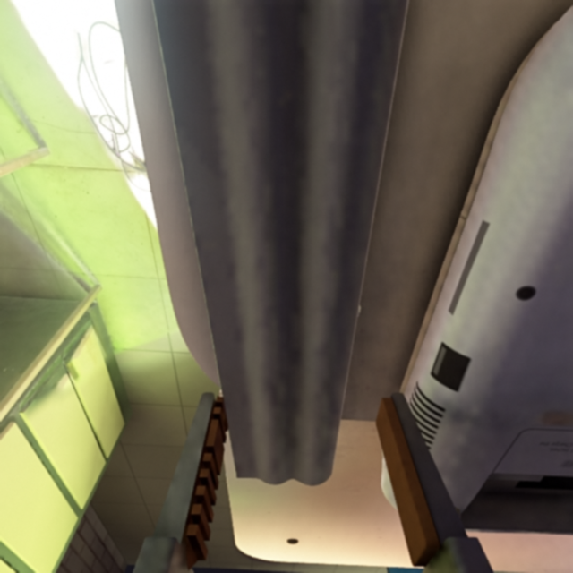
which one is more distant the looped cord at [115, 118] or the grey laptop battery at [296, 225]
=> looped cord
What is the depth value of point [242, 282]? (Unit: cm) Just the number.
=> 9.2
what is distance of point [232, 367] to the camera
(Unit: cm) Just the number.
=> 11.3
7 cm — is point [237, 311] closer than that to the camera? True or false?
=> False
